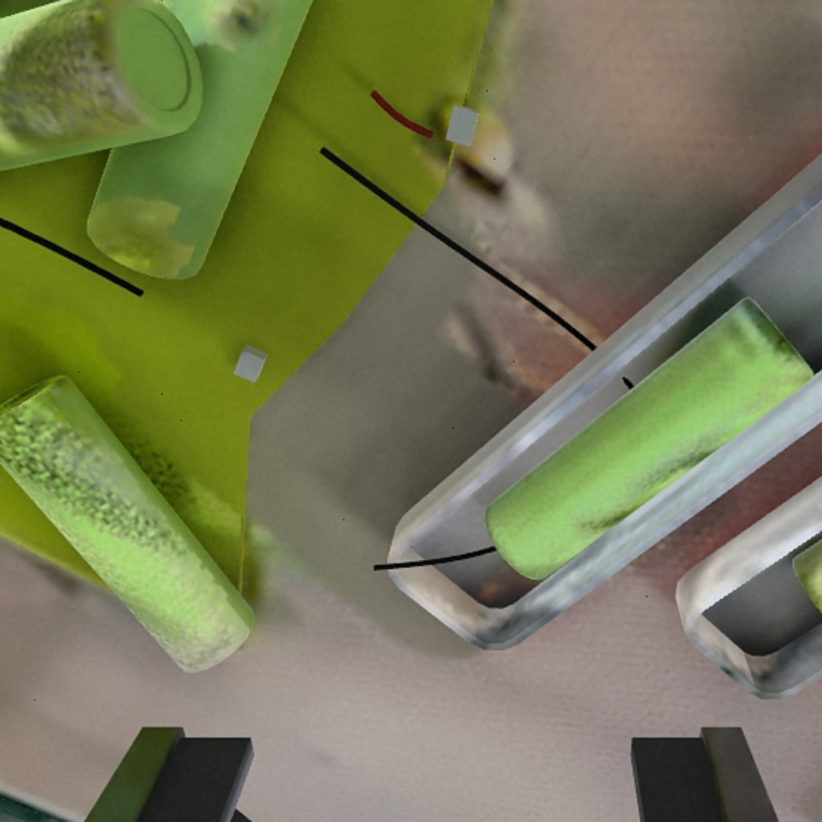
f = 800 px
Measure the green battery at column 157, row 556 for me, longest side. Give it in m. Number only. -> 0.053
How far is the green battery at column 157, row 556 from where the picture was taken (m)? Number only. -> 0.127
